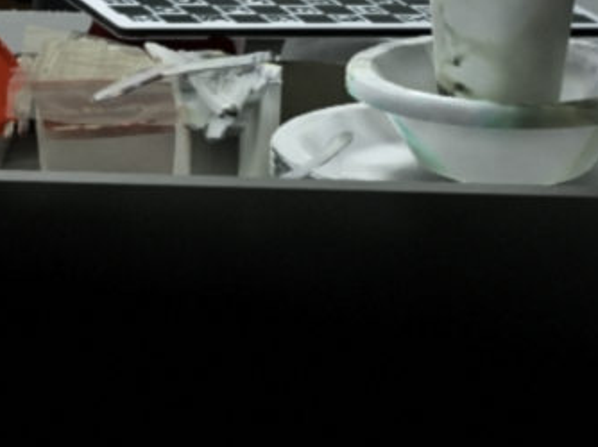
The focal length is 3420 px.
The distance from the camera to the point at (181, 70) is 1.7 m.
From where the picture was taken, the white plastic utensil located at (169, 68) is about 1.7 m away.
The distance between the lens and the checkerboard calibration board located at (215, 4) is 1.9 m.
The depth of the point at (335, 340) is 1.6 m.
